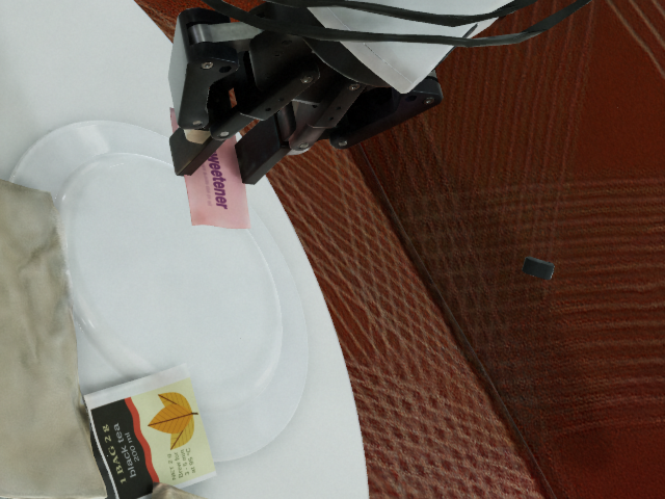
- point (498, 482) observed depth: 169.6 centimetres
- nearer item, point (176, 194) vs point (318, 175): point (176, 194)
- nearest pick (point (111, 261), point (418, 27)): point (418, 27)
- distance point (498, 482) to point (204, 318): 61.1 centimetres
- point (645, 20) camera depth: 165.8 centimetres
